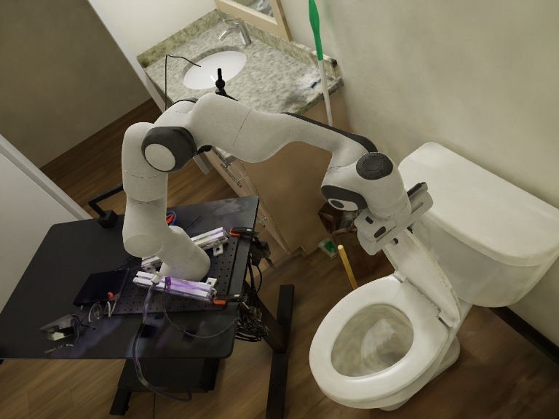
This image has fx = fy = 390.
Operator: how far away is the plunger @ <340, 248> from the camera in this shot
Robot: around 147 centimeters
Operator: I'm wondering how far the plunger @ <340, 248> is from the white toilet seat @ <387, 384>.
Robot: around 49 centimeters
Operator: The white toilet seat @ <387, 384> is less than 55 centimeters from camera, true? (Y/N)
Robot: N
Operator: Estimate the true distance between the long thin pole @ <315, 22> and the white toilet lid @ <428, 272>.
Robot: around 89 centimeters
Operator: how far away is the white toilet lid @ <428, 272> from the camera in this shot
Robot: around 109 centimeters
